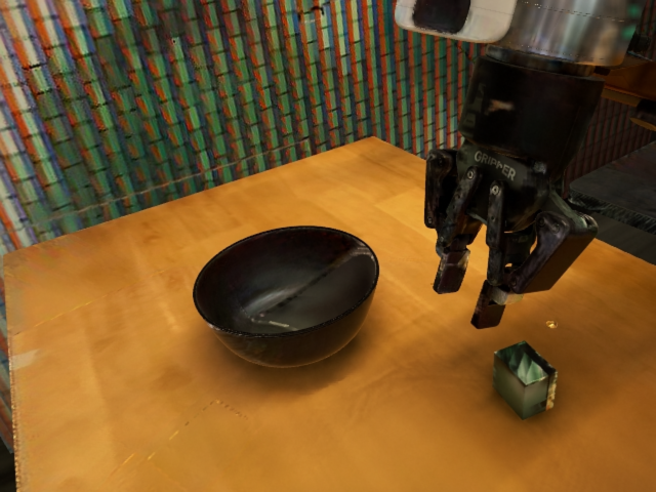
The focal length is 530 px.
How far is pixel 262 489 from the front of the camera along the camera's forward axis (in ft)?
1.230

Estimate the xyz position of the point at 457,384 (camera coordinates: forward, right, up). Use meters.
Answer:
(0.436, 0.106, -0.114)

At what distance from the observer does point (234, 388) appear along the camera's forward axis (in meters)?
0.460

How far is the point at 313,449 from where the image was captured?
39.9cm

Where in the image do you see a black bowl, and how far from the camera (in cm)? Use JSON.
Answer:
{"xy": [327, 301], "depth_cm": 54.0}

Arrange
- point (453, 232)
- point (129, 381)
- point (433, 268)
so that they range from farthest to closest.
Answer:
1. point (433, 268)
2. point (129, 381)
3. point (453, 232)

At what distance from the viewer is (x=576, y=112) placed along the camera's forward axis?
11.66 inches

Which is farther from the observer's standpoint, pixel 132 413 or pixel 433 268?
pixel 433 268

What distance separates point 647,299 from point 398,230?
0.894 ft

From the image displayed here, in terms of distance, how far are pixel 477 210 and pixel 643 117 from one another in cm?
11.3

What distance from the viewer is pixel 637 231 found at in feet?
6.175

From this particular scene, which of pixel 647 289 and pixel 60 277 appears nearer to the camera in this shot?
pixel 647 289

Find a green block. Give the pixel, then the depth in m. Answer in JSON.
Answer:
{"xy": [518, 365], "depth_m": 0.393}

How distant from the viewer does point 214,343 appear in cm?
51.2

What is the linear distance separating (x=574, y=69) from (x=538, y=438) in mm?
254

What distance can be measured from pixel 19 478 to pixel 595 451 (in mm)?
423

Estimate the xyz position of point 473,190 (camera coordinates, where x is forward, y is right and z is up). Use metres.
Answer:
(0.355, 0.097, 0.037)

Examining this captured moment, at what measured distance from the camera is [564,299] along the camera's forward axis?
51.0 cm

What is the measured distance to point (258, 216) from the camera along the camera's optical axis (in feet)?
2.376
